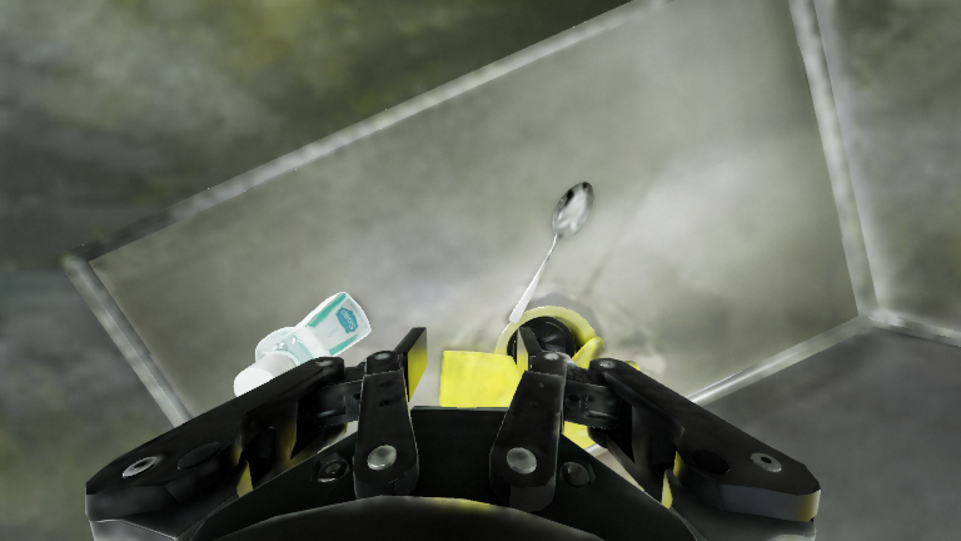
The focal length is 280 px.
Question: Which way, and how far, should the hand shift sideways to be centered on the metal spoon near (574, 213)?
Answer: 9.6 cm to the right

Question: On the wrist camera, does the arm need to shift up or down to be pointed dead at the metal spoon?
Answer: up

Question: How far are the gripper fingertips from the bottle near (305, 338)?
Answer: ~11.5 cm

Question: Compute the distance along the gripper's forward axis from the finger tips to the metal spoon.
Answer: ~12.6 cm

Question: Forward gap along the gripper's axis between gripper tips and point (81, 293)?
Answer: ~9.1 cm

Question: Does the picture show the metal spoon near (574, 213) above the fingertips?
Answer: yes

